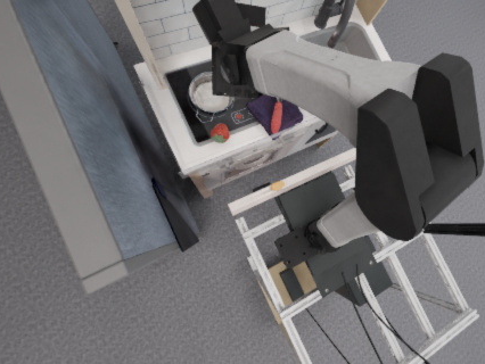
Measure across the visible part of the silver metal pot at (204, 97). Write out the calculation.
Real size: about 9.7 cm
Edge pixels: (191, 80), (221, 113)
Size in the image = sqrt((221 - 191)^2 + (113 - 80)^2) = 45 px
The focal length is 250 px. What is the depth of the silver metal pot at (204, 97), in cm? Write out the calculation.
Distance from the camera = focal length * real size / size in the image = 250 * 9.7 / 45 = 53.9 cm
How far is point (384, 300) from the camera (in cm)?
128.0
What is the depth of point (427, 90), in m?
0.19
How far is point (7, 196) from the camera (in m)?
1.02
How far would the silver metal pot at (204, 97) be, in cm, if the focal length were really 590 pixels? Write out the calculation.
Distance from the camera = focal length * real size / size in the image = 590 * 9.7 / 45 = 127.2 cm
